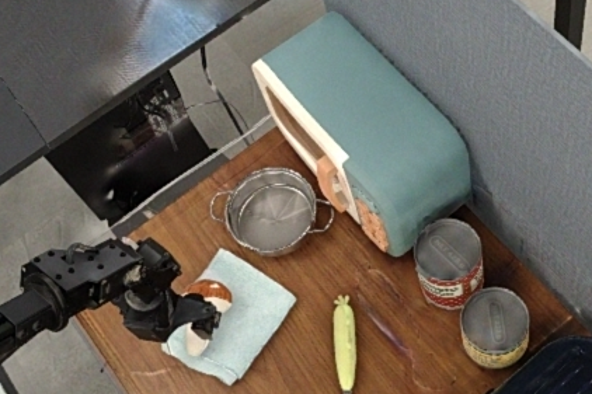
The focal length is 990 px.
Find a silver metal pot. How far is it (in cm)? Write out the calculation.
Location: (270, 218)
Endpoints: (239, 243), (304, 178)
Apparent span = √((304 - 239)² + (243 - 178)²) = 92 px
Physical span ≈ 10.1 cm
Distance from the camera = focal length · physical span / apparent span = 990 · 10.1 / 92 = 108.7 cm
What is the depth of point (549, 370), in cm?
93.7
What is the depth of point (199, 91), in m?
2.025
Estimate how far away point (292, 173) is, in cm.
109.2
